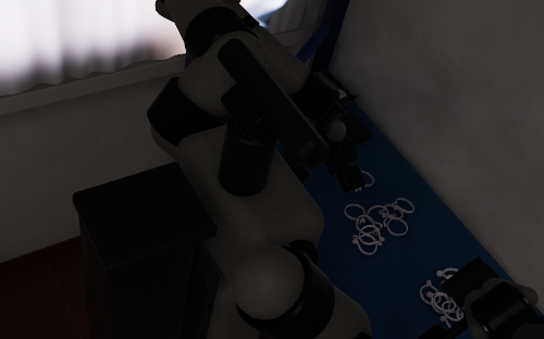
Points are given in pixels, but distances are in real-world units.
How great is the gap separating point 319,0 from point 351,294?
30.73 inches

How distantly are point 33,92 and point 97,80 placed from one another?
0.459 feet

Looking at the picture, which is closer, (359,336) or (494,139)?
(359,336)

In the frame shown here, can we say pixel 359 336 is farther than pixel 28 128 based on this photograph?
No

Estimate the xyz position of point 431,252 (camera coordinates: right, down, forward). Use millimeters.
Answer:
(343, 179, 1310)

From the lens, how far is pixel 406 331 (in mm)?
1175

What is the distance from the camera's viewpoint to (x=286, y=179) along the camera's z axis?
743 mm

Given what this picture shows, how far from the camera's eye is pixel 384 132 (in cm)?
153.3

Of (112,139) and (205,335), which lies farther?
(112,139)

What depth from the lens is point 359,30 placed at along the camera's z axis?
149.9 cm

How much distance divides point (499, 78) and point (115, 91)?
0.942m

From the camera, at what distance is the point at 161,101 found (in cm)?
80.5

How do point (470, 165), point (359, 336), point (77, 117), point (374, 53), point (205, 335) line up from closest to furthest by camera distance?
point (359, 336) → point (205, 335) → point (470, 165) → point (374, 53) → point (77, 117)

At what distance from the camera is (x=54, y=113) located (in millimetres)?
1535

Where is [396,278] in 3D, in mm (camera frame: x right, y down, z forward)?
(256, 224, 1251)

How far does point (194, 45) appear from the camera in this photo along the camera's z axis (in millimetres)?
801

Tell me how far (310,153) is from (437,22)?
0.803m

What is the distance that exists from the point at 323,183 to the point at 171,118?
0.647m

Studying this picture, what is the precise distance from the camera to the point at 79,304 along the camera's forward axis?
74.99 inches

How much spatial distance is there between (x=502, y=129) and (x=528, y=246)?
24.8 cm

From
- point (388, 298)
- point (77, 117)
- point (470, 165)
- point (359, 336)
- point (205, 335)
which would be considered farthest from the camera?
point (77, 117)

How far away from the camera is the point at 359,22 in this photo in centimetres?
148.9

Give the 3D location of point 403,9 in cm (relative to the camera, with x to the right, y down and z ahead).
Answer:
(29.2, -35.7, 134.9)
